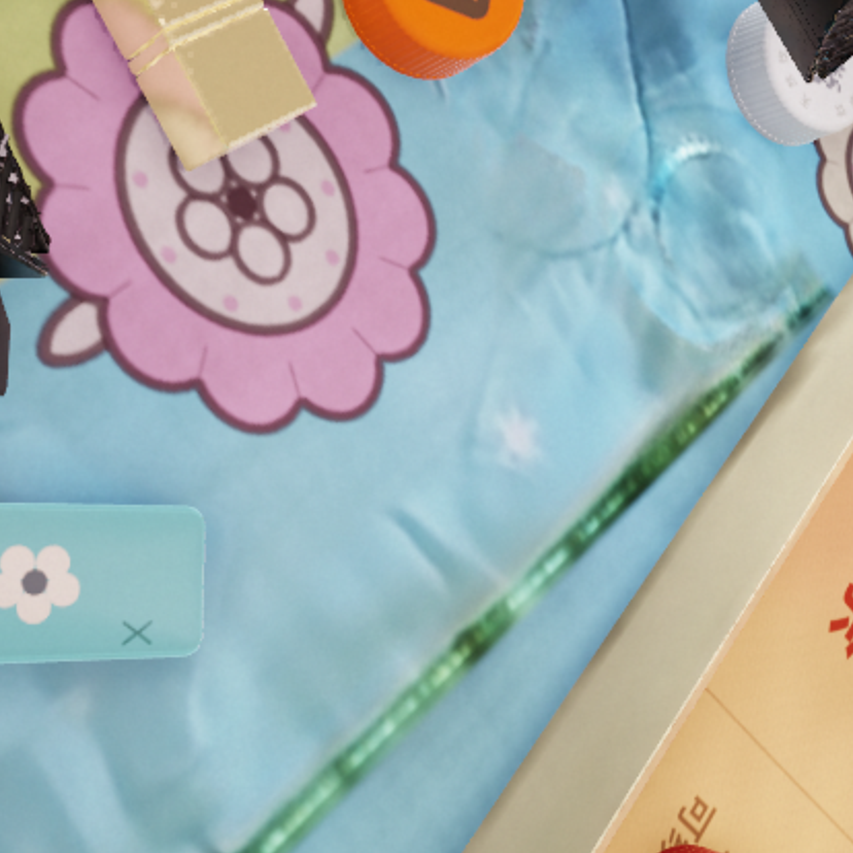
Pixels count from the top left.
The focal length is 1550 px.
1. Please determine how far apart the long beige box at (223,62) and the turquoise rectangular box at (124,573) are. In cm, please. A rough figure will do. Answer in JSON.
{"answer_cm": 8}
2. depth of the turquoise rectangular box at (124,573)
In cm, please. A rough figure will do. Answer in JSON.
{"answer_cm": 23}
